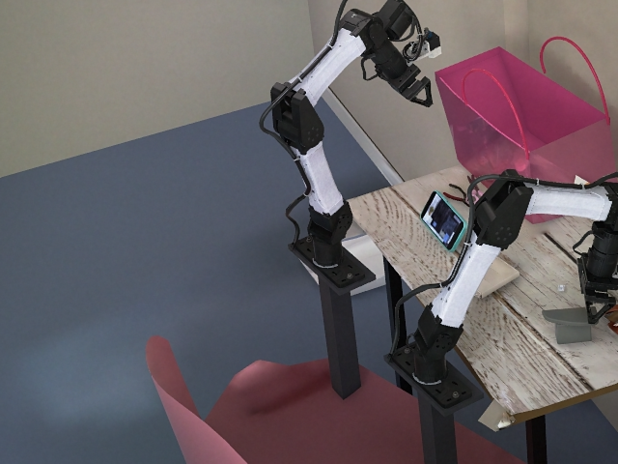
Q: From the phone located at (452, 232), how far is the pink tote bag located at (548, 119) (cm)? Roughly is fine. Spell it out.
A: Forty-five centimetres.
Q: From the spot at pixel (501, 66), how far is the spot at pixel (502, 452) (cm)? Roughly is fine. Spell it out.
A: Ninety-seven centimetres.
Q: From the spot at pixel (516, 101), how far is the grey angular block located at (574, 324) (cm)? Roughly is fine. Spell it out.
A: Eighty-six centimetres.
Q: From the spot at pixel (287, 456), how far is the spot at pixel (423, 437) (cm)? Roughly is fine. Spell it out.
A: Forty-four centimetres.
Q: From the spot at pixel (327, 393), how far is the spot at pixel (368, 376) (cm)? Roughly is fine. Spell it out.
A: Ten centimetres.
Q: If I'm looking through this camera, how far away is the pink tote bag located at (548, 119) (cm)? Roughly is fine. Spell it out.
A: Four hundred twenty-three centimetres.
